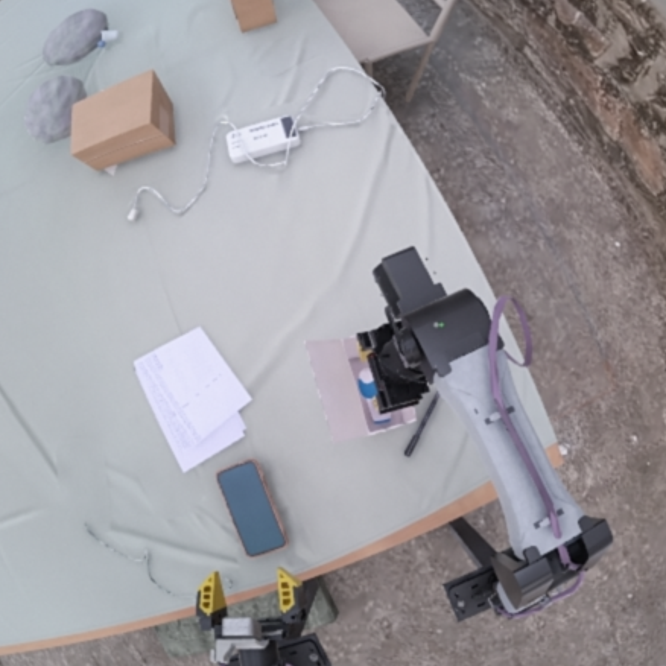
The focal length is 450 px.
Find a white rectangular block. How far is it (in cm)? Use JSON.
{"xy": [268, 133], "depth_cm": 81.0}
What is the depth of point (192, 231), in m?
0.821
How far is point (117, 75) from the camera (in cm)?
89.7
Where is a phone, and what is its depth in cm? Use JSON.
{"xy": [253, 528], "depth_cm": 71.4}
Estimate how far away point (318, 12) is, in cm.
88.8
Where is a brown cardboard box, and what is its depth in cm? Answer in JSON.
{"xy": [149, 122], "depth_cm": 73.8}
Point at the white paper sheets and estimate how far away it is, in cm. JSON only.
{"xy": [199, 383], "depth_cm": 78.2}
